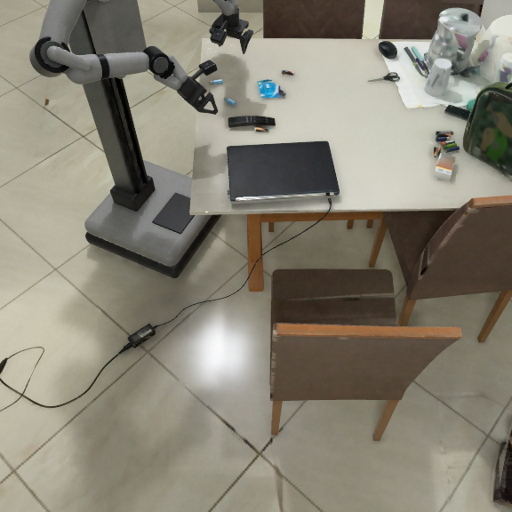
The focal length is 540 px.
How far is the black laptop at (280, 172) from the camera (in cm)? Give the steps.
Physical span ≈ 34.1 cm
Endpoints: (228, 175), (335, 169)
Span in the image = √((335 - 228)² + (175 - 169)²) = 107 px
Distance from the camera = focal length × physical span / span in the image = 540 × 34.1 / 107 = 172.1 cm
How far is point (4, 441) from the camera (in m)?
2.014
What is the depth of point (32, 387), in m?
2.139
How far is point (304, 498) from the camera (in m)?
1.941
